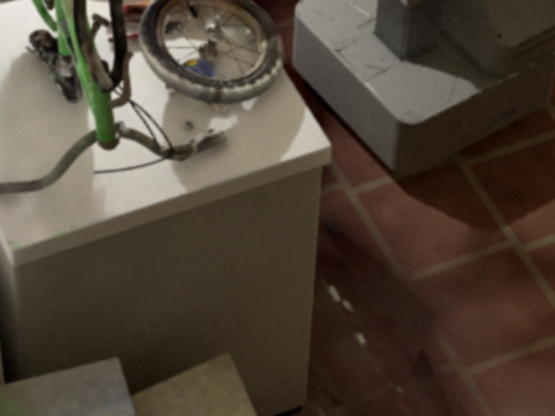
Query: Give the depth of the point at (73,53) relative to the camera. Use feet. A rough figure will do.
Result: About 13ft.
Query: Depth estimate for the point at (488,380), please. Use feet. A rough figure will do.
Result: About 16ft.
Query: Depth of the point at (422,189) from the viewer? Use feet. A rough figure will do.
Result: About 17ft.
